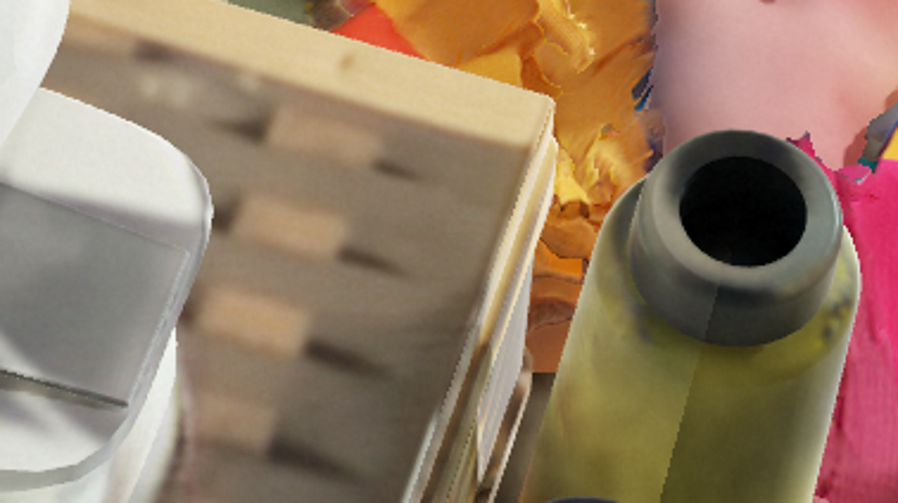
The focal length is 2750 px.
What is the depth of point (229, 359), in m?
0.578
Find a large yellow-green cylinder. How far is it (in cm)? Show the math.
Pixel: (687, 347)
Endpoints: (577, 302), (843, 364)
Size in the image = √((843 - 577)² + (364 - 302)²) = 273 px
Physical size ≈ 5.6 cm
Depth = focal length × physical size / size in the image = 2750 × 5.6 / 273 = 56.4 cm
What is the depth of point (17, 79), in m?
0.421
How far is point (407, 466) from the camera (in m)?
0.567
